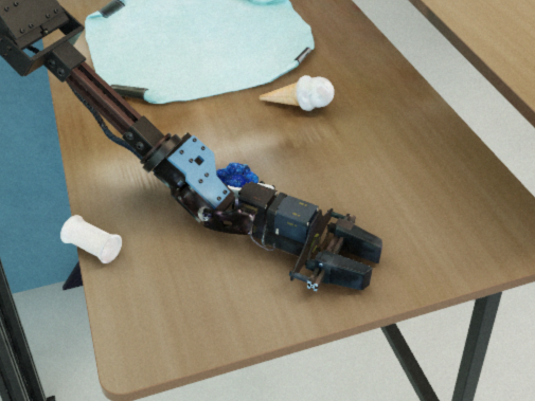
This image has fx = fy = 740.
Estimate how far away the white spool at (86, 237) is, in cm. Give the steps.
Real span ≈ 5.9 cm
Opposite edges: (63, 225), (118, 253)
Span in pixels = √((118 − 63)² + (253 − 225)²) = 62 px
Distance = focal length × real span ÷ span in pixels = 740 × 5.9 ÷ 62 = 70.4 cm
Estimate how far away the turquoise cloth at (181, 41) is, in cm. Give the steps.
Real span ≈ 31.1 cm
Opposite edges: (91, 57), (304, 21)
Span in pixels = √((304 − 91)² + (57 − 21)²) = 216 px
Distance = focal length × real span ÷ span in pixels = 740 × 31.1 ÷ 216 = 106.5 cm
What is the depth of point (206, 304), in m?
0.673
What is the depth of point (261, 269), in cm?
70.8
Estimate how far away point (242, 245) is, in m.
0.732
